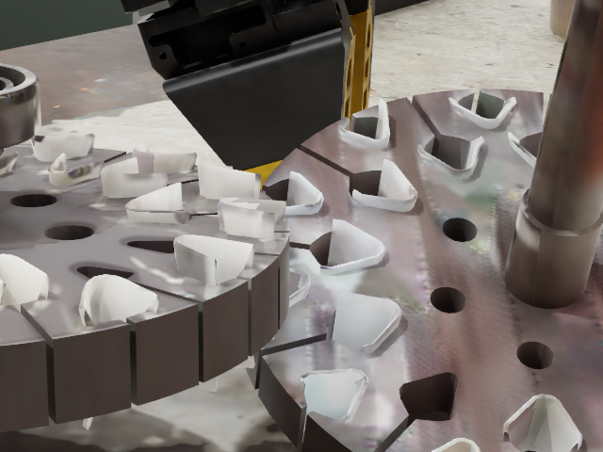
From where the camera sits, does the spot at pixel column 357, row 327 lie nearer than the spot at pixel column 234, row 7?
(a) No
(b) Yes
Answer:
b
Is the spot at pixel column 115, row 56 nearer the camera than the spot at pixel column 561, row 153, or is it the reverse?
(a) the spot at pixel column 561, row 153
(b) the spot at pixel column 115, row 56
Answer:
a
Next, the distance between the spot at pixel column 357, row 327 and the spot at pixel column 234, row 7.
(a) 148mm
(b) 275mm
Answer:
a
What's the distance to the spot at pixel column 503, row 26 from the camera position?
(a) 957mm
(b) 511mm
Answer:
a
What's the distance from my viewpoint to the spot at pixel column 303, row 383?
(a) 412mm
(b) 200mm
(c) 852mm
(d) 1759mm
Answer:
a
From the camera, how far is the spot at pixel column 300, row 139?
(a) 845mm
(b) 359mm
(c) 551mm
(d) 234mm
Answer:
c
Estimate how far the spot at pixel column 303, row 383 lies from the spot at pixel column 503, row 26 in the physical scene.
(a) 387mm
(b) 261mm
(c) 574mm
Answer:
c
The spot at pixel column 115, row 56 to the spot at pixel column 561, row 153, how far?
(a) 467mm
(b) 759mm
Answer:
a
